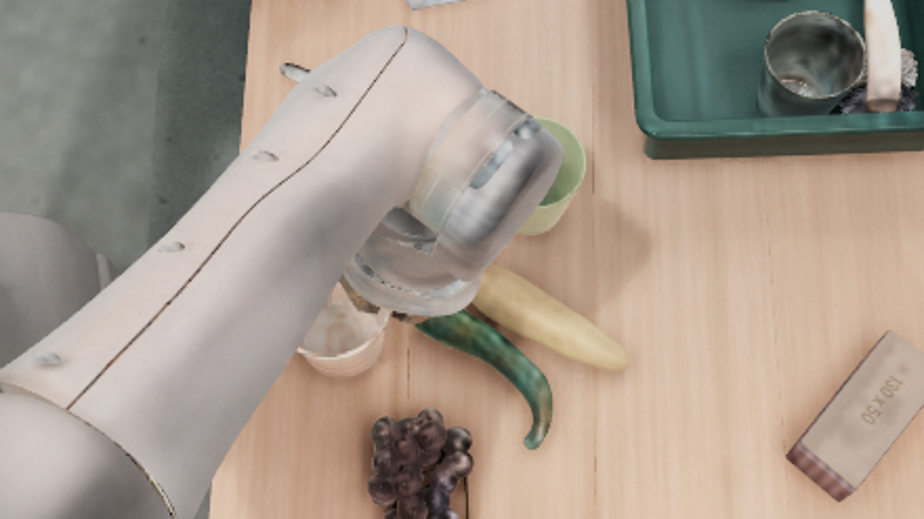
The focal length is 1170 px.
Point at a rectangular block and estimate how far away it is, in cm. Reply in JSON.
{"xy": [904, 389], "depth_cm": 88.4}
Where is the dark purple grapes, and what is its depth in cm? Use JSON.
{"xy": [393, 469], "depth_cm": 88.8}
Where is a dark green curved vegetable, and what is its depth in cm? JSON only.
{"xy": [490, 349], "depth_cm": 92.3}
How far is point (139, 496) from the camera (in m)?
0.405
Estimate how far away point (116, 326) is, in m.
0.438
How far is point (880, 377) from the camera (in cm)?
88.8
